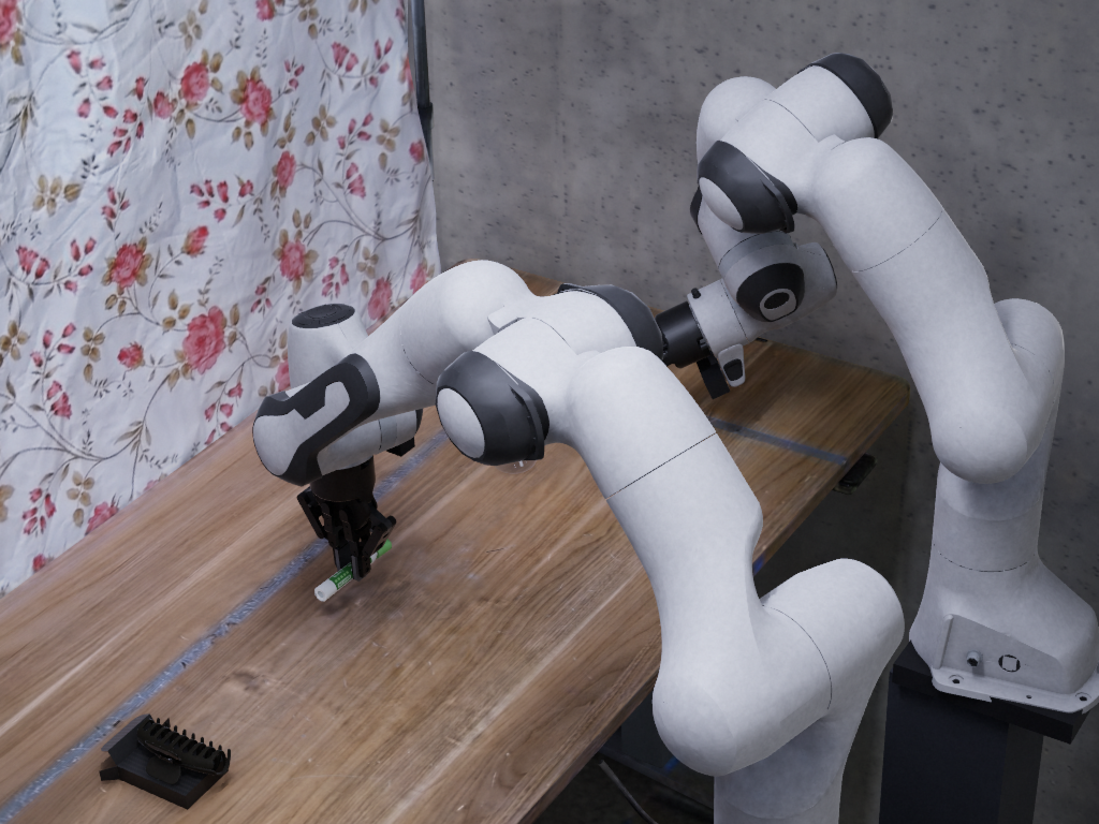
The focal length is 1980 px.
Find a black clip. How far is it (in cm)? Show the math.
Position in the image: (164, 771)
Endpoints: (167, 784), (187, 738)
Apparent span = sqrt((187 - 167)^2 + (784 - 738)^2) = 50 px
Actual span: about 5.6 cm
Distance = focal length * actual span / apparent span = 1980 * 5.6 / 50 = 221.8 cm
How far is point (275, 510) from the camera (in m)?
2.501
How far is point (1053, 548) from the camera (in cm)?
271.3
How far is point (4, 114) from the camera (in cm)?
221.4
